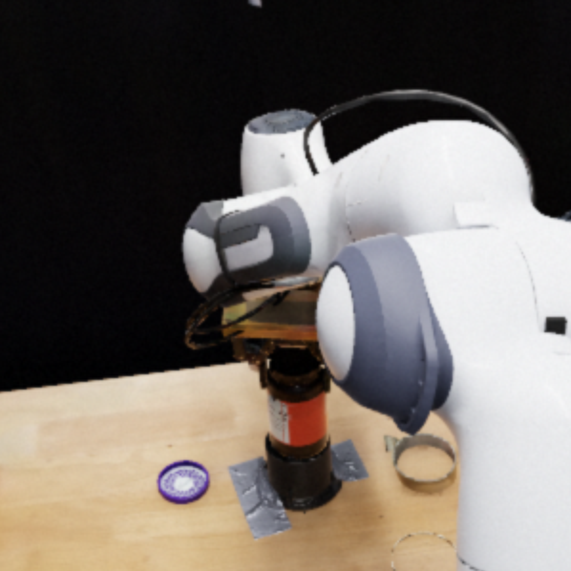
Q1. the camera and the tape roll located at (444, 482) more than 0.7 metres apart? Reply YES or NO.
A1. YES

Q2. How far away from the viewer does the jar located at (289, 371) sit? No need to be exact.
A2. around 1.3 metres

Q3. Compare the depth of the spot at pixel (134, 346) and the spot at pixel (33, 533); which is closer to the camera?
A3. the spot at pixel (33, 533)

Q4. Depth reading at the spot at pixel (44, 298)? No need to be exact.
A4. around 1.8 metres

